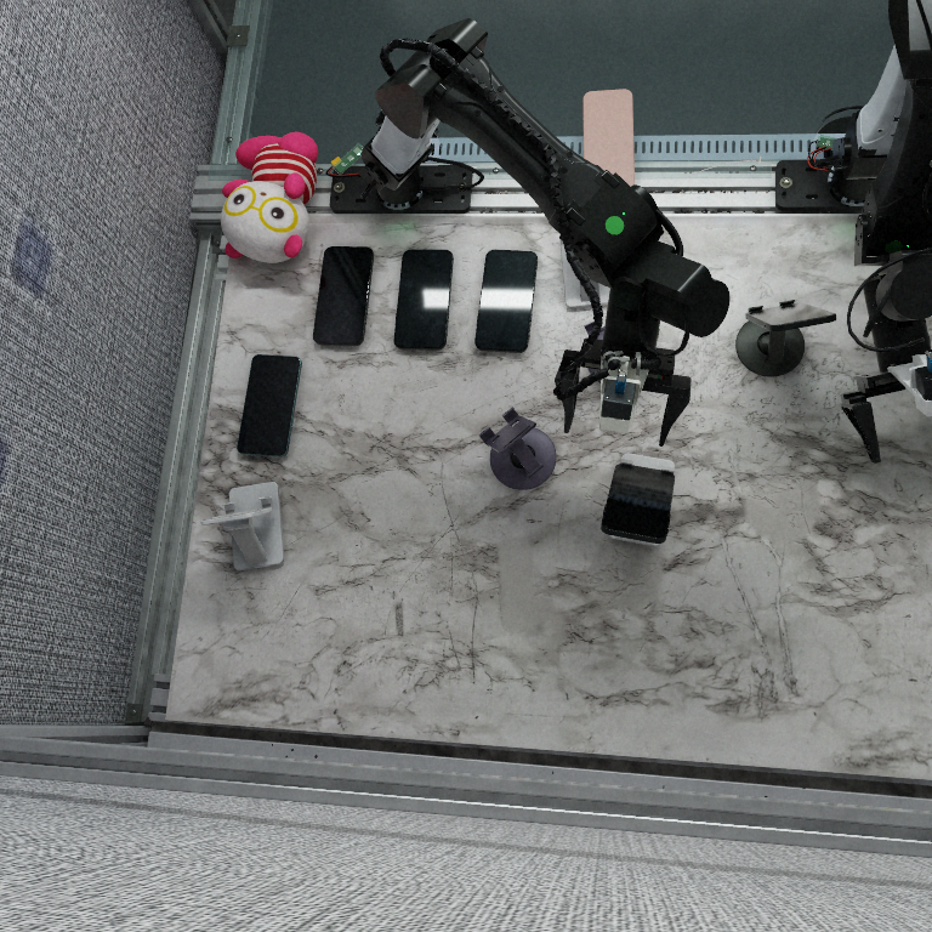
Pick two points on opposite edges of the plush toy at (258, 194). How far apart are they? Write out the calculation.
Real size ≈ 12.6 cm
Edges: (222, 189), (309, 201)
Apparent size = √((309 - 222)² + (201 - 189)²) = 88 px
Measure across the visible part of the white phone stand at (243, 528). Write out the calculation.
Real size ≈ 11.0 cm
Edges: (237, 488), (249, 568)
Apparent size = √((249 - 237)² + (568 - 488)²) = 81 px
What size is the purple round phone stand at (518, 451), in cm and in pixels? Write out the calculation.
Real size ≈ 8.3 cm
Edges: (493, 473), (542, 432)
Apparent size = √((542 - 493)² + (473 - 432)²) = 64 px
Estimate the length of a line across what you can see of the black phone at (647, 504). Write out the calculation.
Real size ≈ 7.0 cm
Edges: (608, 497), (670, 509)
Apparent size = √((670 - 608)² + (509 - 497)²) = 63 px
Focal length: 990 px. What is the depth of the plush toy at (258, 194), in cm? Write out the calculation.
Distance from the camera = focal length × real size / apparent size = 990 × 12.6 / 88 = 141.8 cm
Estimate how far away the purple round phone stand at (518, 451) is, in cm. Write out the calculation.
Distance from the camera = focal length × real size / apparent size = 990 × 8.3 / 64 = 128.4 cm
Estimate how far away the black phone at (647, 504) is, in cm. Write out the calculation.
Distance from the camera = focal length × real size / apparent size = 990 × 7.0 / 63 = 110.0 cm
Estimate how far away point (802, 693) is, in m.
1.153
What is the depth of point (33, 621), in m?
1.084
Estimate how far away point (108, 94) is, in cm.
121.1
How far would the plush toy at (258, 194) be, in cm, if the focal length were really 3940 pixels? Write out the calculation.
Distance from the camera = focal length × real size / apparent size = 3940 × 12.6 / 88 = 564.1 cm
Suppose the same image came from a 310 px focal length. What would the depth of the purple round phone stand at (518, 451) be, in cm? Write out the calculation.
Distance from the camera = focal length × real size / apparent size = 310 × 8.3 / 64 = 40.2 cm
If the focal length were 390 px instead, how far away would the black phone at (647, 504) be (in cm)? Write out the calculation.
Distance from the camera = focal length × real size / apparent size = 390 × 7.0 / 63 = 43.3 cm
